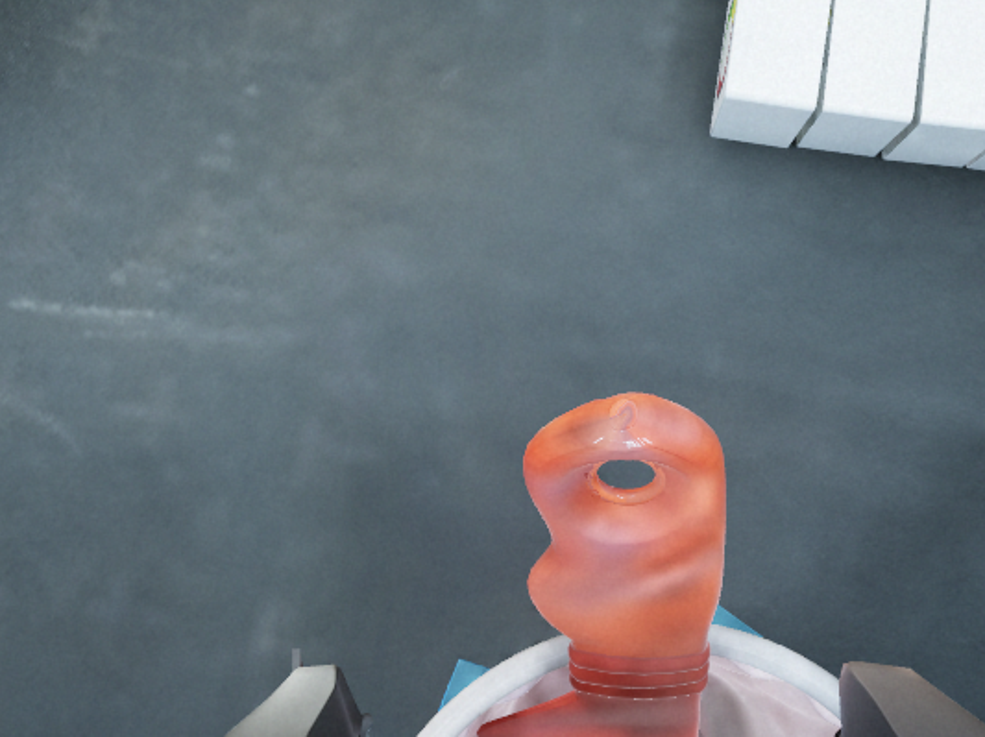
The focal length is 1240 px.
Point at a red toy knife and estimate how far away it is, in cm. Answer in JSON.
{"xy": [662, 575], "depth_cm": 17.4}
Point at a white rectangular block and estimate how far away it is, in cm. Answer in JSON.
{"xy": [762, 104], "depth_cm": 29.0}
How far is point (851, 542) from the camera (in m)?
0.317
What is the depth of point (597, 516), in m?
0.164
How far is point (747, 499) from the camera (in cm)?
31.8
